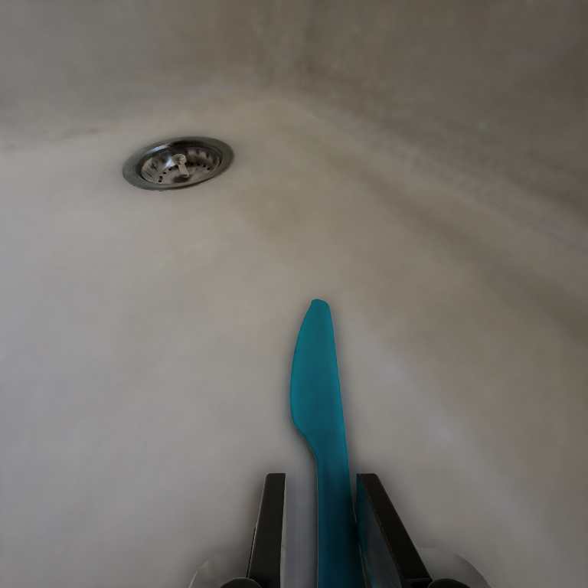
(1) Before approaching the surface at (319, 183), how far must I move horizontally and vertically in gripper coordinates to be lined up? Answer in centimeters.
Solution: In the gripper's frame, pointing the fingers straight at the surface at (319, 183) calls for a shift of 1.4 cm to the right and 18.5 cm up.
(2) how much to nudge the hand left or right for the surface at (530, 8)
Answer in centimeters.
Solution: 14.8 cm to the right or so.
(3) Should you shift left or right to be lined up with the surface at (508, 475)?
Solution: It's right for the surface at (508, 475).
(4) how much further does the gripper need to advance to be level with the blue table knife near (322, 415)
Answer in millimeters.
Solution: The blue table knife near (322, 415): 18 mm.
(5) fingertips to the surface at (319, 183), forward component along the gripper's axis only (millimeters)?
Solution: 120 mm forward.
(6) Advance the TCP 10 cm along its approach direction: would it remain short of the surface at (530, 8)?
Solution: No
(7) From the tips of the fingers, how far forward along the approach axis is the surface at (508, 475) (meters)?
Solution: The surface at (508, 475) is 0.010 m ahead.
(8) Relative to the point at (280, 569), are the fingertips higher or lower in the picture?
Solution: The fingertips are higher in the picture.
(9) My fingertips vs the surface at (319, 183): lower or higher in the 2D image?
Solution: In the 2D image, the fingertips appear lower than the surface at (319, 183).
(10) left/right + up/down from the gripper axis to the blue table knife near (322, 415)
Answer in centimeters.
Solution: It's 0.3 cm to the right and 2.2 cm up in the gripper's frame.
